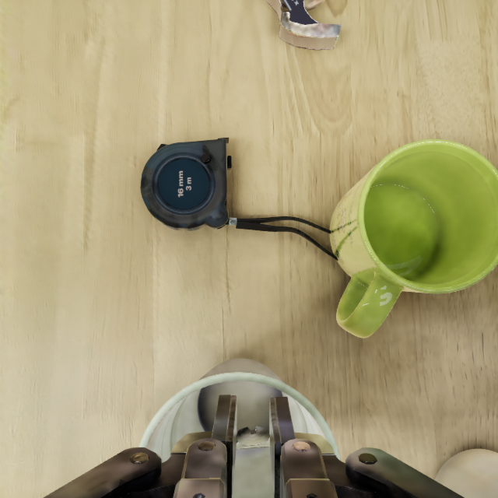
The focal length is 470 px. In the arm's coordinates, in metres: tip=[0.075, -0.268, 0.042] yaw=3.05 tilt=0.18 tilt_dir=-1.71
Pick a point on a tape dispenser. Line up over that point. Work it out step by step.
Tape dispenser: pixel (309, 35)
Going straight down, the gripper lands at: (249, 365)
Gap right in the image ≈ 0.045 m
Gap up in the image ≈ 0.234 m
Image right, in the arm's axes = (cos(yaw), sin(yaw)) = (cos(3.05), sin(3.05)) = (-0.996, 0.091)
Image up, in the arm's axes = (-sin(yaw), cos(yaw)) = (-0.091, -0.996)
Move = gap right · image right + gap up · image up = 0.045 · (-0.996, 0.091) + 0.234 · (-0.091, -0.996) = (-0.066, -0.229) m
New position = tip + move = (0.075, -0.268) + (-0.066, -0.229) = (0.009, -0.497) m
Length of the move = √((-0.066)² + (-0.229)²) = 0.238 m
Lined up already (within 0.02 m)? 0.238 ≥ 0.02, so no
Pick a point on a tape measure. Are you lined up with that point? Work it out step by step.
Tape measure: pixel (200, 201)
Going straight down, the gripper lands at: (249, 365)
Gap right in the image ≈ -0.033 m
Gap up in the image ≈ 0.109 m
Image right, in the arm's axes = (cos(yaw), sin(yaw)) = (cos(3.05), sin(3.05)) = (-0.996, 0.091)
Image up, in the arm's axes = (-sin(yaw), cos(yaw)) = (-0.091, -0.996)
Move = gap right · image right + gap up · image up = -0.033 · (-0.996, 0.091) + 0.109 · (-0.091, -0.996) = (0.023, -0.112) m
New position = tip + move = (0.075, -0.268) + (0.023, -0.112) = (0.098, -0.380) m
Length of the move = √(0.023² + (-0.112)²) = 0.114 m
Lined up (within 0.02 m)? 0.114 ≥ 0.02, so no
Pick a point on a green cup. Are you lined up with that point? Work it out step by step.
Green cup: pixel (388, 218)
Going straight down, the gripper lands at: (249, 365)
Gap right in the image ≈ 0.101 m
Gap up in the image ≈ 0.101 m
Image right, in the arm's axes = (cos(yaw), sin(yaw)) = (cos(3.05), sin(3.05)) = (-0.996, 0.091)
Image up, in the arm's axes = (-sin(yaw), cos(yaw)) = (-0.091, -0.996)
Move = gap right · image right + gap up · image up = 0.101 · (-0.996, 0.091) + 0.101 · (-0.091, -0.996) = (-0.110, -0.091) m
New position = tip + move = (0.075, -0.268) + (-0.110, -0.091) = (-0.035, -0.359) m
Length of the move = √((-0.110)² + (-0.091)²) = 0.143 m
Lined up (within 0.02 m)? 0.143 ≥ 0.02, so no
